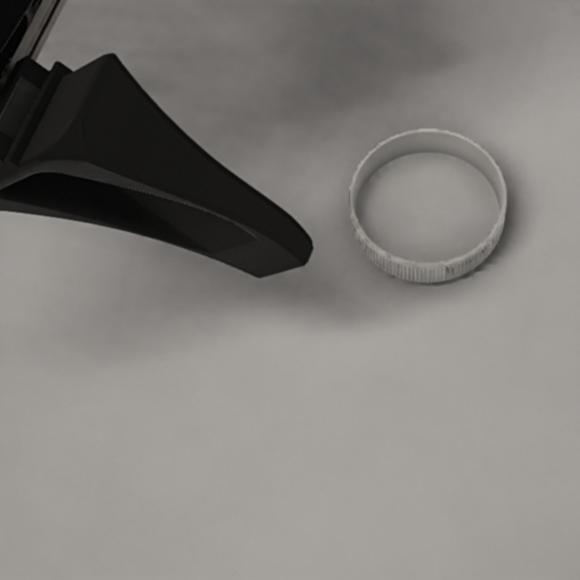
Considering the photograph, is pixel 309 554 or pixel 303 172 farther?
pixel 303 172

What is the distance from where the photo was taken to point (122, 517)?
40.3 centimetres

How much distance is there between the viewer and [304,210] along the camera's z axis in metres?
0.435

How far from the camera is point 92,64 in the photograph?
12.71 inches

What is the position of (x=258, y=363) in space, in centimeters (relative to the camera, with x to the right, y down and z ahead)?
(-0.8, 1.8, 41.7)

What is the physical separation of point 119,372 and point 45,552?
49mm

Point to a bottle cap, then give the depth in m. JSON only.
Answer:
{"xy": [408, 192], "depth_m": 0.433}

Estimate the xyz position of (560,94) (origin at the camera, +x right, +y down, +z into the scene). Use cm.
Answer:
(7.2, -5.2, 44.5)

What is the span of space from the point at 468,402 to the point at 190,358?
70 millimetres

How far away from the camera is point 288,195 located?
1.436ft

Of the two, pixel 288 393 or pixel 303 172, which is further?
pixel 303 172

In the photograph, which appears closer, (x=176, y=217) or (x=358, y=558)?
(x=176, y=217)

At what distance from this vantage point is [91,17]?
467mm

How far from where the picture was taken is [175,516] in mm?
402

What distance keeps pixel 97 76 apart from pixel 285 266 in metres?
0.070

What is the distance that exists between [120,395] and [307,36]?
115mm

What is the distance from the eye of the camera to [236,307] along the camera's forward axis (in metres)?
0.425

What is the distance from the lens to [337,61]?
17.90 inches
